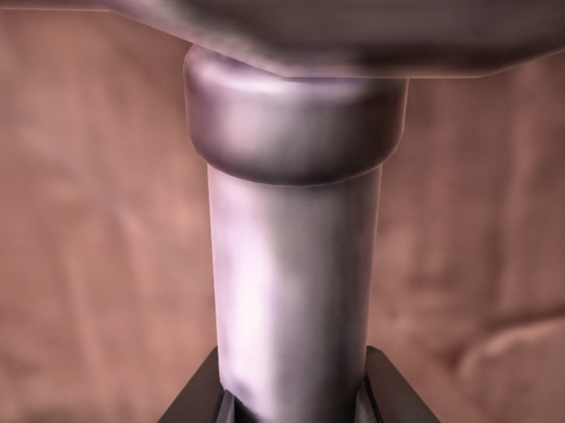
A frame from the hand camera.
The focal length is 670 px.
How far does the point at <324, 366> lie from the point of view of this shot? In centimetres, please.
It's 7.7cm away.
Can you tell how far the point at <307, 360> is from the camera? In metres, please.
Depth: 0.076m.
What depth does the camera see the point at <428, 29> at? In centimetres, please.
Somewhere near 5.2cm.
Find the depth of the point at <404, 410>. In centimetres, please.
Looks like 8.0cm.
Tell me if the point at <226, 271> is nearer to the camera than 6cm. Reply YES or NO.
NO
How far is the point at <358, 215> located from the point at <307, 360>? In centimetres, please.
~1.9cm
